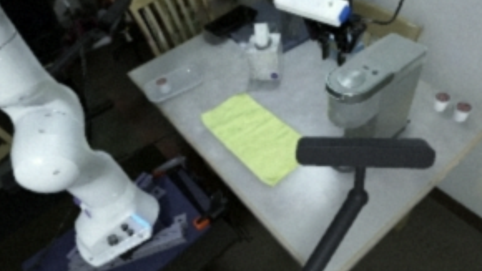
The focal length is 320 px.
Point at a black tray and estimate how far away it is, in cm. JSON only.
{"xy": [246, 14], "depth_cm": 151.9}
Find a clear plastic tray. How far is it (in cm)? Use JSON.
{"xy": [185, 77], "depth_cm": 130.8}
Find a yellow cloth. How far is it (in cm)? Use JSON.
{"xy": [251, 138], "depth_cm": 104.8}
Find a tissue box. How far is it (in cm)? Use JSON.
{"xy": [271, 68], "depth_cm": 118.1}
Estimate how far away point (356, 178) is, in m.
0.43
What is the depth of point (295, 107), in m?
1.12
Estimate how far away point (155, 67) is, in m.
1.38
